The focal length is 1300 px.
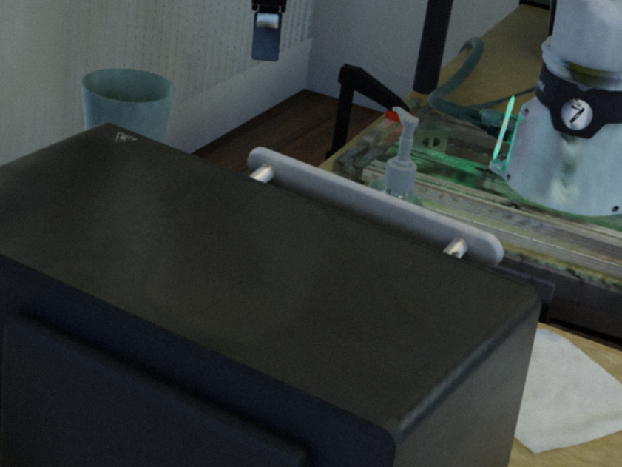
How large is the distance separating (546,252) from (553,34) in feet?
0.780

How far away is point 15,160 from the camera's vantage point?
878 millimetres

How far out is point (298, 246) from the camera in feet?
2.691

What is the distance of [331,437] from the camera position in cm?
67.9

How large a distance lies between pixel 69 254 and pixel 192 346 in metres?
0.112

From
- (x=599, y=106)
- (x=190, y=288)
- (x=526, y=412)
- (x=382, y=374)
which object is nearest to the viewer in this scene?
(x=382, y=374)

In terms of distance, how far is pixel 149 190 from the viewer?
0.863 metres

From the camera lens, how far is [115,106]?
120.0 centimetres

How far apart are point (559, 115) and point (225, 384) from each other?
2.563 ft

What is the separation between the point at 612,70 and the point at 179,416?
0.800m

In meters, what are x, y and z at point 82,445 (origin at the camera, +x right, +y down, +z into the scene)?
(-0.133, 0.124, 0.760)

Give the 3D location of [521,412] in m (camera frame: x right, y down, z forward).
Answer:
(0.171, 0.146, 1.056)

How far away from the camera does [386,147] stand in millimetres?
1548

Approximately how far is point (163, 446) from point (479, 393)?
187 millimetres

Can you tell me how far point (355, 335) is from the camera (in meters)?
0.733

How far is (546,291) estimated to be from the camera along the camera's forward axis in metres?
1.415

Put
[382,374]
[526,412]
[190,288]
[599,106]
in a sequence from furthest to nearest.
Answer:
[599,106] > [526,412] > [190,288] > [382,374]

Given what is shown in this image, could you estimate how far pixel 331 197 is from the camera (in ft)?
2.985

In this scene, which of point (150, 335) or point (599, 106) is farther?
point (599, 106)

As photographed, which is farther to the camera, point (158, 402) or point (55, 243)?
point (55, 243)

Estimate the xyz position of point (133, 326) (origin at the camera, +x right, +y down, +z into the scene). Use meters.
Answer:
(-0.099, 0.052, 0.728)

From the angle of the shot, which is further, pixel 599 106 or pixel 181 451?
pixel 599 106

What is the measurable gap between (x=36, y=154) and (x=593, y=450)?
1.603 feet
